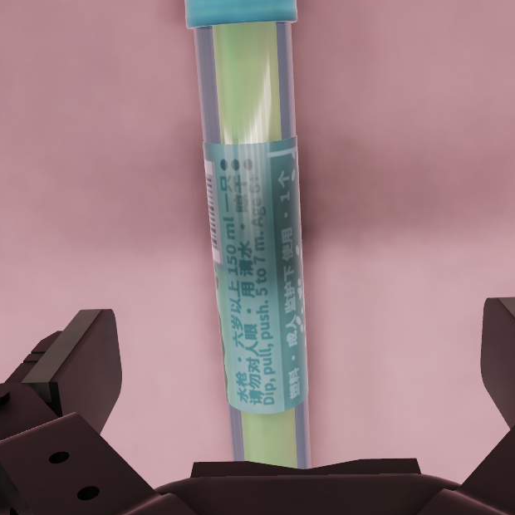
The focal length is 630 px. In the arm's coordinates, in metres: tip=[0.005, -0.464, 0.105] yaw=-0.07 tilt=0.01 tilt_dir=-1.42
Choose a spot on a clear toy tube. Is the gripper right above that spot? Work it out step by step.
Clear toy tube: pixel (276, 414)
Going straight down, the gripper lands at: (295, 281)
Gap right in the image ≈ -0.007 m
Gap up in the image ≈ -0.041 m
Image right, in the arm's axes = (cos(yaw), sin(yaw)) = (cos(-0.07), sin(-0.07)) = (0.998, -0.070)
Image up, in the arm's axes = (-sin(yaw), cos(yaw)) = (0.070, 0.998)
Move = gap right × image right + gap up × image up = -0.007 × (0.998, -0.070) + (-0.041) × (0.070, 0.998) = (-0.010, -0.040) m
Goal = tip + move = (0.005, -0.464) + (-0.010, -0.040) = (-0.005, -0.504) m
Length of the move = √((-0.010)² + (-0.040)²) = 0.041 m
Lined up (within 0.02 m)? 0.041 ≥ 0.02, so no
